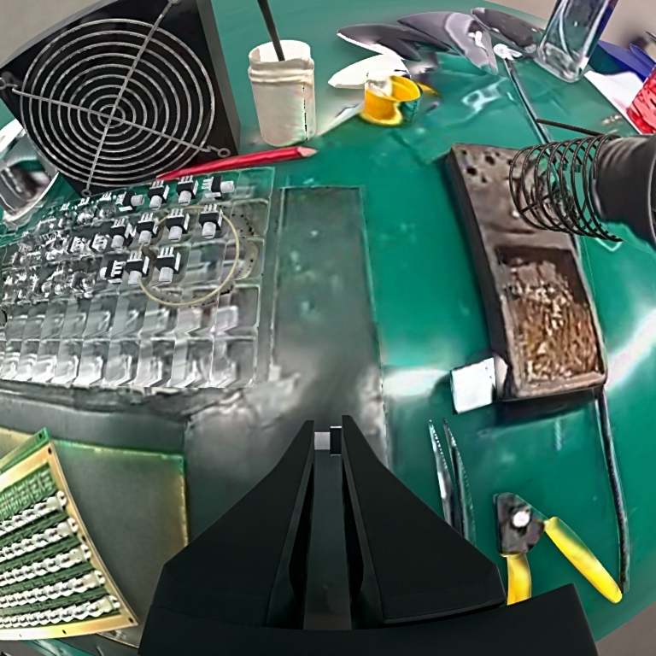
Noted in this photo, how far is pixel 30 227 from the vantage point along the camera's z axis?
6.52 inches

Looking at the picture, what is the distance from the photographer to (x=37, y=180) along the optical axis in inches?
6.46

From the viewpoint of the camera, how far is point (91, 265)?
15.6 centimetres

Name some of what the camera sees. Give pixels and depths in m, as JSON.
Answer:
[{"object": "brown soldering iron stand", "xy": [535, 251], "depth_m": 0.151}, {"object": "yellow handled pliers", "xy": [514, 530], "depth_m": 0.110}, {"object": "white plastic container", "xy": [278, 94], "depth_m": 0.144}]

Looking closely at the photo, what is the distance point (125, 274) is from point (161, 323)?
37 millimetres

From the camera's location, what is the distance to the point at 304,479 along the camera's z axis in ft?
0.253

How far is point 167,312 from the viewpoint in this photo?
14.6 cm

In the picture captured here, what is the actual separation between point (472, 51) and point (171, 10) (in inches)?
9.38

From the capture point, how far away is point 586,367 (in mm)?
132

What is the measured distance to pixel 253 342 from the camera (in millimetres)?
140

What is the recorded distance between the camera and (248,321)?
144 millimetres

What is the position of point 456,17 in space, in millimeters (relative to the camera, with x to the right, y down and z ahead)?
(133, -322, 214)

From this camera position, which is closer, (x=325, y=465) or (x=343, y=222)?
(x=325, y=465)

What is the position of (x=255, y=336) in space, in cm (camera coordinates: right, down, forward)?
(-3.1, 0.4, 13.8)

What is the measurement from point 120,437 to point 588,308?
244mm

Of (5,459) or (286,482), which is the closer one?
(286,482)

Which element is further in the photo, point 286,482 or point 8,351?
point 8,351

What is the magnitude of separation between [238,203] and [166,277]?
2.12 inches
